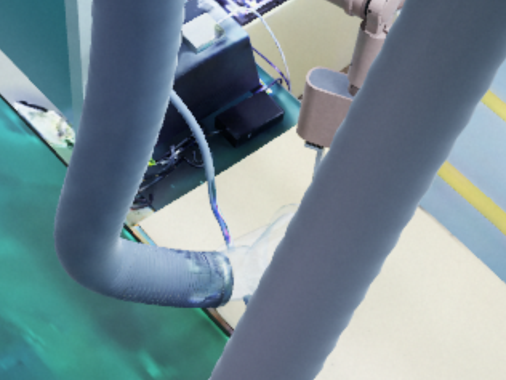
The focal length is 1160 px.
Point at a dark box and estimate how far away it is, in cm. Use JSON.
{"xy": [202, 58], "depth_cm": 180.0}
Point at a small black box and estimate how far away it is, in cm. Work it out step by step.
Location: (250, 116)
Opposite edges: (222, 134), (276, 102)
Apparent size = √((276 - 222)² + (134 - 102)²) = 63 px
Actual size ≈ 10.8 cm
Distance = focal length × actual size / apparent size = 1160 × 10.8 / 63 = 198.9 cm
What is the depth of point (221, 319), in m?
1.70
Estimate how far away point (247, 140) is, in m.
1.89
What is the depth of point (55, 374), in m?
1.63
